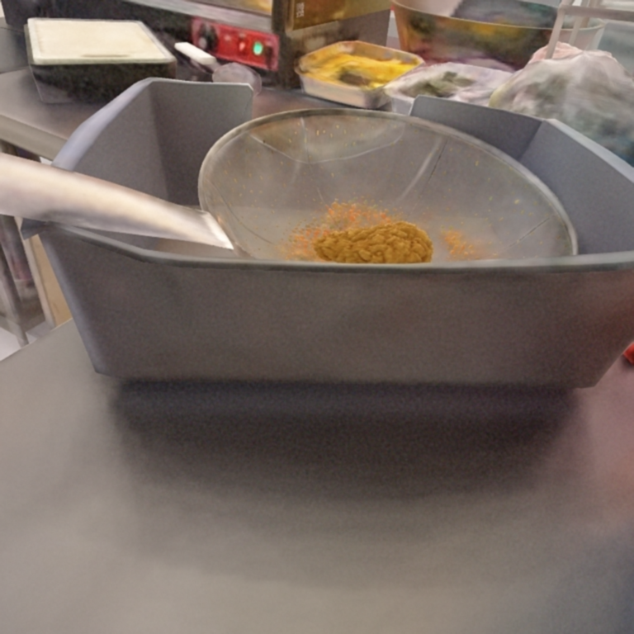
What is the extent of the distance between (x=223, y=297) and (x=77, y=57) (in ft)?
3.111

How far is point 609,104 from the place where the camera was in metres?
0.813

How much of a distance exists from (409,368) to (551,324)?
0.290 ft

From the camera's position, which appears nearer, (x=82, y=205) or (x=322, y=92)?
(x=82, y=205)

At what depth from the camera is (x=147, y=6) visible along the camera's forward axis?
126.8 cm

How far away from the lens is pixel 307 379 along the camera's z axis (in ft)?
1.154

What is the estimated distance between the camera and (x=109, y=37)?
115.1 centimetres

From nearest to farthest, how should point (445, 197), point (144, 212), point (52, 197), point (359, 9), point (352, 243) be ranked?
point (52, 197)
point (144, 212)
point (352, 243)
point (445, 197)
point (359, 9)

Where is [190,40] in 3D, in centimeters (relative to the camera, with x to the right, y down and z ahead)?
(-29.6, -64.6, 125.6)

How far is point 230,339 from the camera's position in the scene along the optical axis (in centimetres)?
31.6

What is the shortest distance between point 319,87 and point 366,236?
838mm

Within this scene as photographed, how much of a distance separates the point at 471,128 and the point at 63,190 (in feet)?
1.339

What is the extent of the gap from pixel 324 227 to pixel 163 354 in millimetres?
221

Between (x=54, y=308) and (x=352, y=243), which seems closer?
(x=352, y=243)

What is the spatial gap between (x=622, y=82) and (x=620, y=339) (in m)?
0.694

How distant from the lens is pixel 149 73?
1.043 meters

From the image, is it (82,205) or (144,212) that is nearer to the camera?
(82,205)

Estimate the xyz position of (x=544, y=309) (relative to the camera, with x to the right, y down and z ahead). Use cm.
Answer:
(12.9, -0.4, 30.4)

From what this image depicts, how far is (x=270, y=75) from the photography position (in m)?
1.196

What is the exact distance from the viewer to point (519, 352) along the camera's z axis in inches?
13.22

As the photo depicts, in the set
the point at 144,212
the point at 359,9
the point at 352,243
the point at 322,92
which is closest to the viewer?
the point at 144,212

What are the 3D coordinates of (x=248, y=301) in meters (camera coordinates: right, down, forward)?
(-0.037, -0.008, 0.288)

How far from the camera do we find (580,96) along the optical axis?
0.821 m
